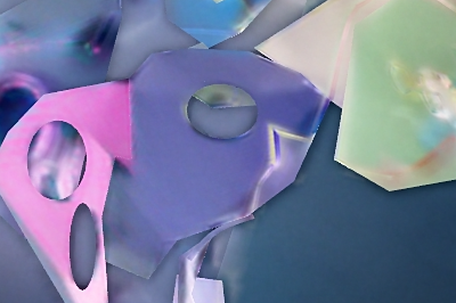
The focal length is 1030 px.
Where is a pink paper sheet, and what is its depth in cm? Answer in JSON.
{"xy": [51, 223], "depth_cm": 77.5}
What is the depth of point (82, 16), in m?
0.86
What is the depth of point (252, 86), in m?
0.83
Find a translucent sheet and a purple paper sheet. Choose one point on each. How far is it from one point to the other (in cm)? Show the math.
Translucent sheet: pixel (54, 41), depth ≈ 84.7 cm
Purple paper sheet: pixel (196, 196), depth ≈ 79.0 cm
Difference across the image ≈ 16.9 cm
Depth difference = 84.7 - 79.0 = 5.7 cm
Distance = √(difference across the image² + depth difference²) = √(16.9² + 5.7²) = 17.8 cm
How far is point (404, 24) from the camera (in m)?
0.86
